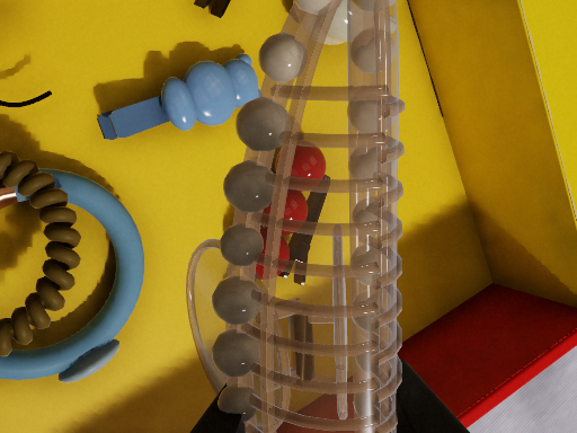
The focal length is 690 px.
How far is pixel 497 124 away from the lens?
259mm

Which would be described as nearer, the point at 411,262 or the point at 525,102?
the point at 525,102

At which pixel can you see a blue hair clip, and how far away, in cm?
[201,100], 22.4 cm

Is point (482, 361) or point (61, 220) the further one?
point (482, 361)

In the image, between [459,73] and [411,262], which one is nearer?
[459,73]

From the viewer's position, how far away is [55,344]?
0.218m

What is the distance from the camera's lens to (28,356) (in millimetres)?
212

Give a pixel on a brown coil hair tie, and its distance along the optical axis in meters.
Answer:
[60, 229], 0.197 meters

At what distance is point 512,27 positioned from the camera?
233 millimetres

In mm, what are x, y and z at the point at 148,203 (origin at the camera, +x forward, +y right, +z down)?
(232, -47, -4)

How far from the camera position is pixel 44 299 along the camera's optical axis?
0.643 feet

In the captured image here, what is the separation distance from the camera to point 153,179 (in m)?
0.232

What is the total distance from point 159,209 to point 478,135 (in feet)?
0.419

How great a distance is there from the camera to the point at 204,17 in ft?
0.771

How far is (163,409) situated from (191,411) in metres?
0.010

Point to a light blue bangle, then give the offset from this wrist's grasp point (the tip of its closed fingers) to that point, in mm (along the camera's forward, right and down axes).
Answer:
(80,356), offset (105, -70, 15)

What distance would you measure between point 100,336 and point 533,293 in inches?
6.87

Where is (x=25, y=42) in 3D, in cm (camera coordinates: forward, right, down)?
(21.0, -8.0, -5.3)

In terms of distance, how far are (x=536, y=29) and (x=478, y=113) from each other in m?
0.043

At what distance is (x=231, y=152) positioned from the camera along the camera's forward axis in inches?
9.62
